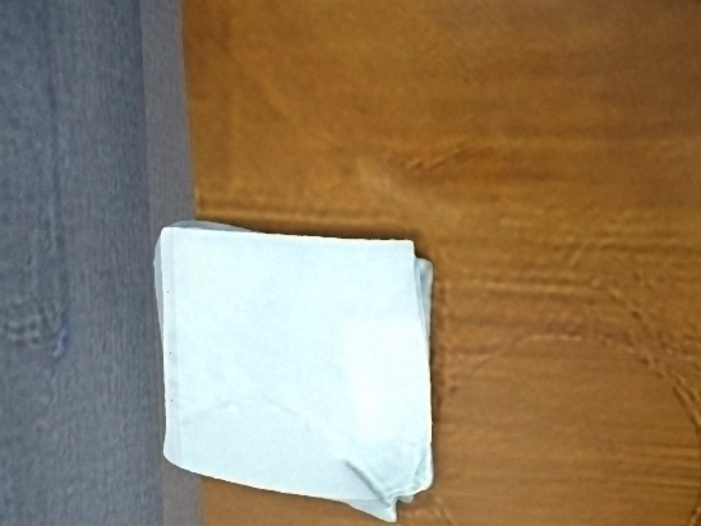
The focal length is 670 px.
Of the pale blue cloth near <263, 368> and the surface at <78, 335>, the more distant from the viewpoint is the surface at <78, 335>.
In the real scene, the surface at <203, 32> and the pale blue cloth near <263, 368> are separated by 13.5 cm, point to point.
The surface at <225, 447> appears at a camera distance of 28.3 cm.
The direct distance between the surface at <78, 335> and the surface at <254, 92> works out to 16.8 cm.
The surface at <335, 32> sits 25.7 cm from the camera.
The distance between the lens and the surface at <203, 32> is 26.9 cm.
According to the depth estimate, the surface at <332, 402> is 26.9 cm from the camera.
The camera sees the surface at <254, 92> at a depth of 26.7 cm.
